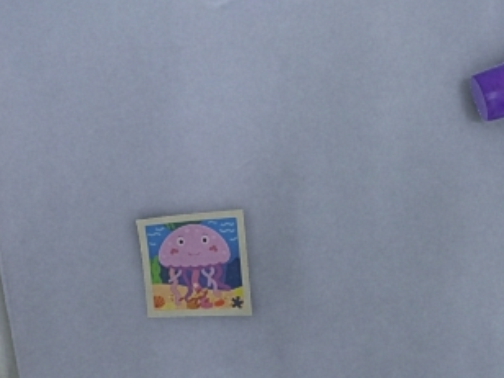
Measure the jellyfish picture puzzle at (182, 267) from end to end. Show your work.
Actual size: about 6.6 cm
Edge pixels: (144, 271), (246, 262)
Size in pixels = sqrt((246 - 144)^2 + (271 - 262)^2) = 102 px
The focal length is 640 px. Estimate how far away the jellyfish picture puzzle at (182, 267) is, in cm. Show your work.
Depth = focal length * actual size / size in pixels = 640 * 6.6 / 102 = 41.4 cm
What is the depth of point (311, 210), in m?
0.402
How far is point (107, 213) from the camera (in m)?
0.413
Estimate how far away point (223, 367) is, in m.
0.416
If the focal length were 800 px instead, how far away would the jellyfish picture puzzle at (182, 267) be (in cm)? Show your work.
Depth = focal length * actual size / size in pixels = 800 * 6.6 / 102 = 51.8 cm
